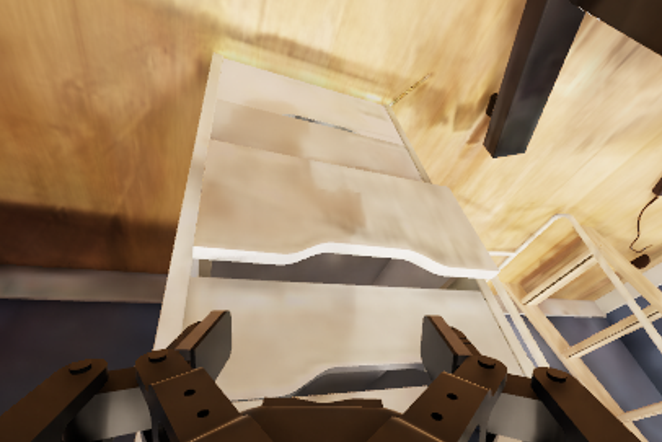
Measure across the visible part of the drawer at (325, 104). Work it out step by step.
Real span ~ 32.1 cm
Opposite edges: (220, 78), (391, 121)
Apparent span = sqrt((391 - 220)**2 + (121 - 78)**2) = 176 px
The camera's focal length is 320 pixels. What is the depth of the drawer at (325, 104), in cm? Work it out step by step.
Distance from the camera = focal length * real span / apparent span = 320 * 32.1 / 176 = 58.4 cm
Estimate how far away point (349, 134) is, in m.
0.552
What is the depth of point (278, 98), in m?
0.547
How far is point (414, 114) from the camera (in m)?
0.750
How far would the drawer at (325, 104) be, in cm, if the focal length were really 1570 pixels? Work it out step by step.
Distance from the camera = focal length * real span / apparent span = 1570 * 32.1 / 176 = 286.3 cm
